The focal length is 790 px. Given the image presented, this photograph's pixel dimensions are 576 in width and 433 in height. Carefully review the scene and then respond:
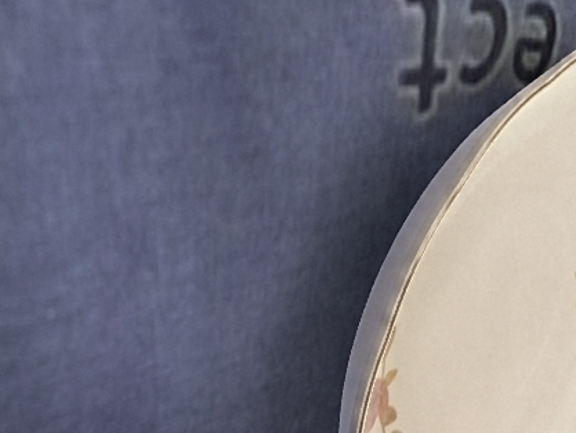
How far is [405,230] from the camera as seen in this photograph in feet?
0.367

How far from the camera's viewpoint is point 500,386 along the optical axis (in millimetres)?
163

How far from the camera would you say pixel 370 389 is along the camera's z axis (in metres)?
0.103

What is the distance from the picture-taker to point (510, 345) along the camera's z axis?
161 mm

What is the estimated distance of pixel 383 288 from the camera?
0.355ft

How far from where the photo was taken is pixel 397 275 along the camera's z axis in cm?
10.4
